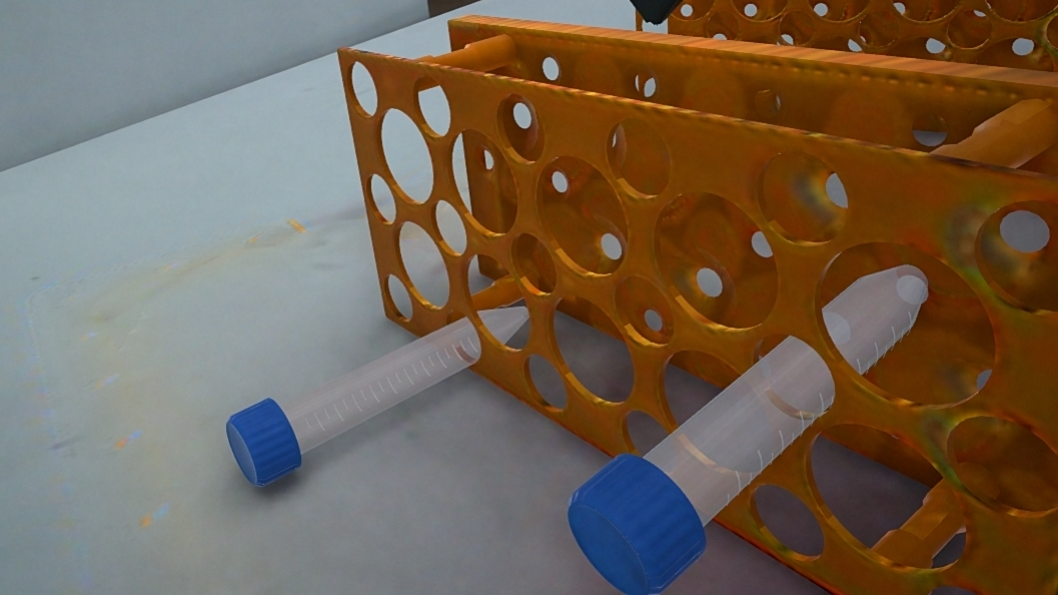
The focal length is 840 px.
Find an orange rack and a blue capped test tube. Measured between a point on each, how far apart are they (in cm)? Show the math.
Orange rack: at (733, 175), depth ≈ 16.1 cm
Blue capped test tube: at (356, 394), depth ≈ 24.0 cm
Offset across the image ≈ 10.0 cm
Depth offset = 24.0 − 16.1 = 7.9 cm
Total distance = √(offset across the image² + depth offset²) = √(10.0² + 7.9²) = 12.7 cm
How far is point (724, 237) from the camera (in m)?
0.226
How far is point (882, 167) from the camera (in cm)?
13.6
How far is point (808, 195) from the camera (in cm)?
20.3
